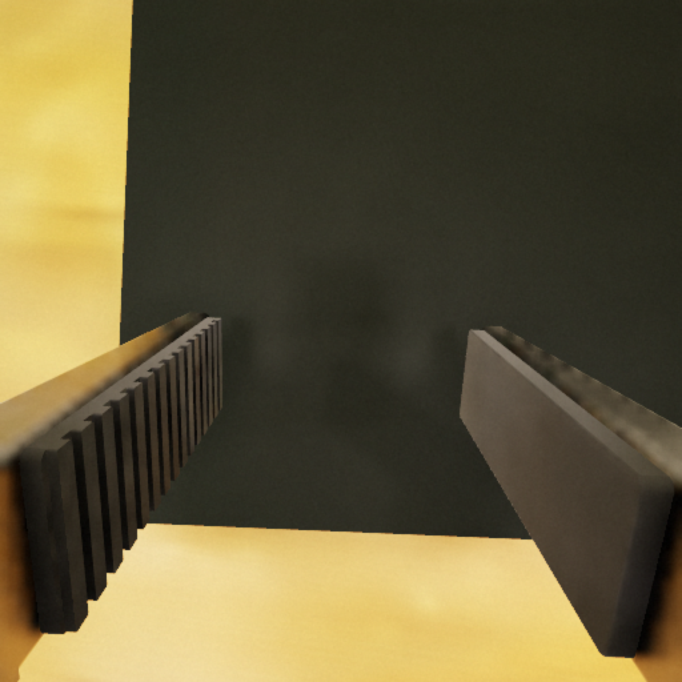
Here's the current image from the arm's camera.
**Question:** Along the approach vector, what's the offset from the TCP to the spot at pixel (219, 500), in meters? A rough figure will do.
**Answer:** 0.03 m

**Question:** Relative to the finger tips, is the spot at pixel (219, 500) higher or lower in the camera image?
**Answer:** lower

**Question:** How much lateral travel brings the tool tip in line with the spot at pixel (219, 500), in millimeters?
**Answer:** left: 39 mm

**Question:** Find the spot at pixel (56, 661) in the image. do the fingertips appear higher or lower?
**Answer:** higher

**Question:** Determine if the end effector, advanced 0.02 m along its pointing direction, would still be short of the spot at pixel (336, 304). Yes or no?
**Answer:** yes

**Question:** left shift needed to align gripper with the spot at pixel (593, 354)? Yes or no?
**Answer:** no

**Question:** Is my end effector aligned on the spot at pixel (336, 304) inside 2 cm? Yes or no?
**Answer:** yes

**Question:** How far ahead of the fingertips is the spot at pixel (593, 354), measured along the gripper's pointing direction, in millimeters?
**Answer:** 39 mm

